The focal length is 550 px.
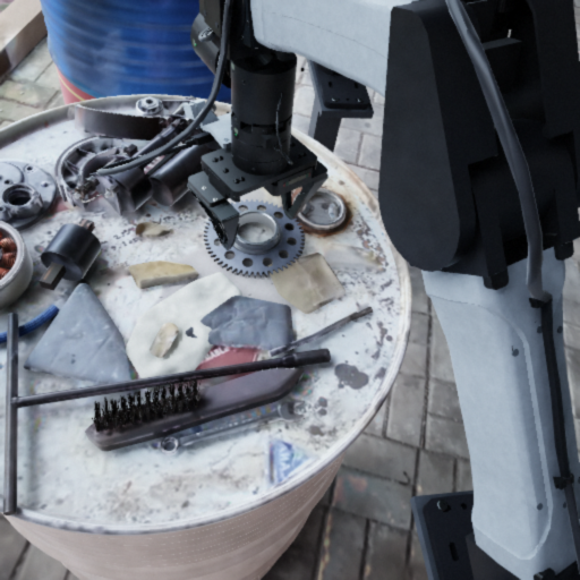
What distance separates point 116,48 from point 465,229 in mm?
1070

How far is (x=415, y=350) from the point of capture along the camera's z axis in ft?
5.368

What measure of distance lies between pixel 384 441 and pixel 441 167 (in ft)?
4.263

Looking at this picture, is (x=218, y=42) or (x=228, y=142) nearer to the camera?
(x=218, y=42)

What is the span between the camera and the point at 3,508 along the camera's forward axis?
42.9 cm

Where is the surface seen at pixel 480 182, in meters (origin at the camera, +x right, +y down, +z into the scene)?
(0.090, -0.050, 0.256)

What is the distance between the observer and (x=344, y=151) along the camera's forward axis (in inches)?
84.13

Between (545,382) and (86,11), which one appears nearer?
(545,382)

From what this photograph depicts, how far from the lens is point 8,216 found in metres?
0.606

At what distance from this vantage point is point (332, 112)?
0.809 m

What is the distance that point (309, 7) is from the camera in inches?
13.42

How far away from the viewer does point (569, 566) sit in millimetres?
326

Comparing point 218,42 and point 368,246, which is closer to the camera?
point 218,42

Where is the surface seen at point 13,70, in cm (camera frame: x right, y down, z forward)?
(-107.5, -85.1, 211.8)

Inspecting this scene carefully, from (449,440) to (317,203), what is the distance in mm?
1025

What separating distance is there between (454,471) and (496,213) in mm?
1321

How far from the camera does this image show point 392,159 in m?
0.280
